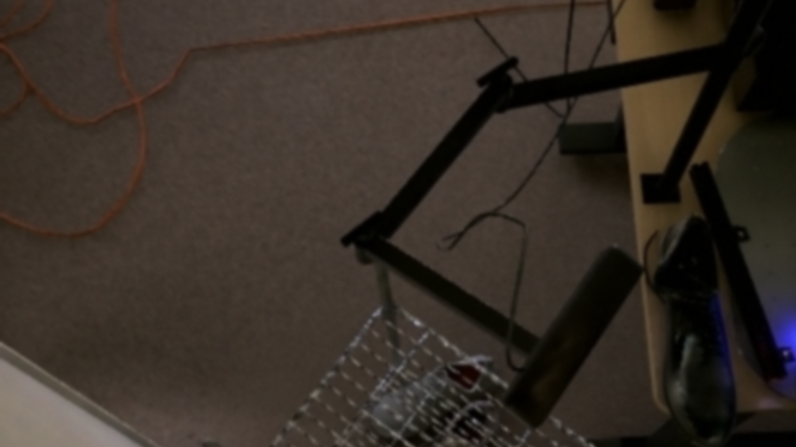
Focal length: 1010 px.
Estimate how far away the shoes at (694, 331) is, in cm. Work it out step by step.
Actual size ≈ 8.6 cm
Opposite edges: (663, 337), (725, 327)
Size in the image = √((725 − 663)² + (337 − 327)²) = 63 px
Depth = focal length × actual size ÷ size in the image = 1010 × 8.6 ÷ 63 = 137.9 cm
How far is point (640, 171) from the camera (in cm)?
148.3
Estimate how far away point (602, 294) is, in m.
0.86
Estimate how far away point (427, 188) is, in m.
1.05
